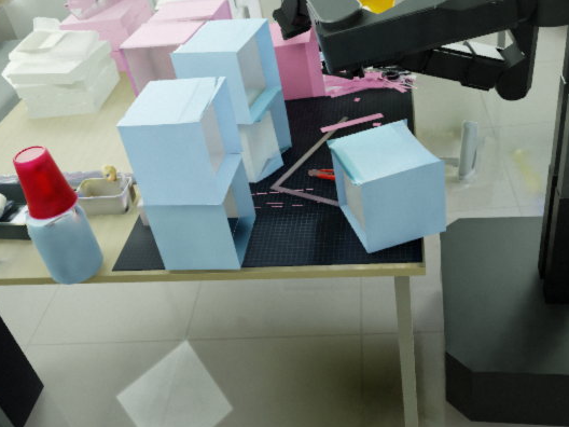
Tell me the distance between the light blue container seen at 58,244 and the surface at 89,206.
Approx. 234 mm
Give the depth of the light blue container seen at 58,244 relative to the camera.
Approx. 1131 mm
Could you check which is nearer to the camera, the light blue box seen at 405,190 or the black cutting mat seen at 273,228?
The light blue box
